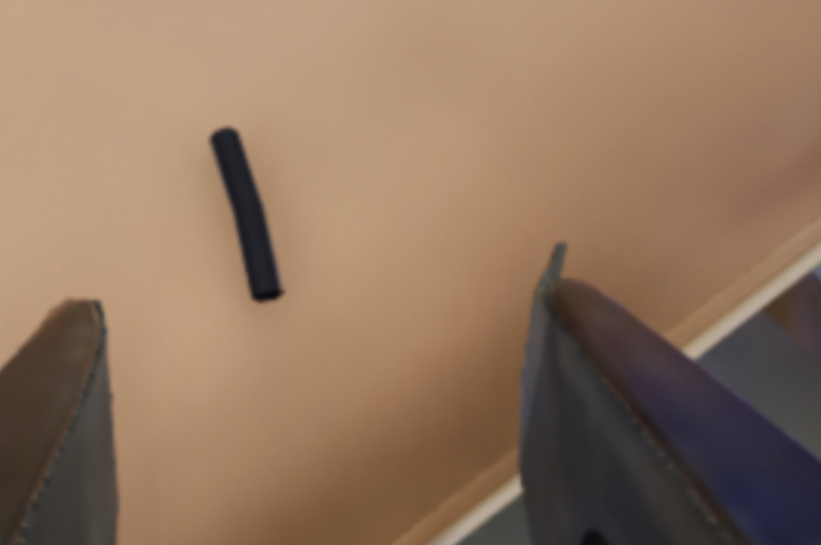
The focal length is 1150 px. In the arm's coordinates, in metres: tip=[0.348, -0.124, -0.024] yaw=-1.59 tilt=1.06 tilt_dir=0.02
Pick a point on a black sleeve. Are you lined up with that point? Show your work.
Black sleeve: pixel (240, 200)
Spot straight below the gripper: (324, 409)
Offset right in the picture ~ -0.007 m
Offset up in the picture ~ 0.020 m
Picture right, in the arm's axes = (cos(yaw), sin(yaw)) = (cos(-1.59), sin(-1.59)) = (-0.019, -1.000)
Picture up, in the arm's axes = (-sin(yaw), cos(yaw)) = (1.000, -0.019)
Move = offset right * picture right + offset up * picture up = -0.007 * (-0.019, -1.000) + 0.020 * (1.000, -0.019) = (0.020, 0.007) m
Goal = tip + move = (0.348, -0.124) + (0.020, 0.007) = (0.368, -0.117) m
Length of the move = sqrt(0.020**2 + 0.007**2) = 0.021 m
Lined up (within 0.02 m)? 0.021 >= 0.02, so no
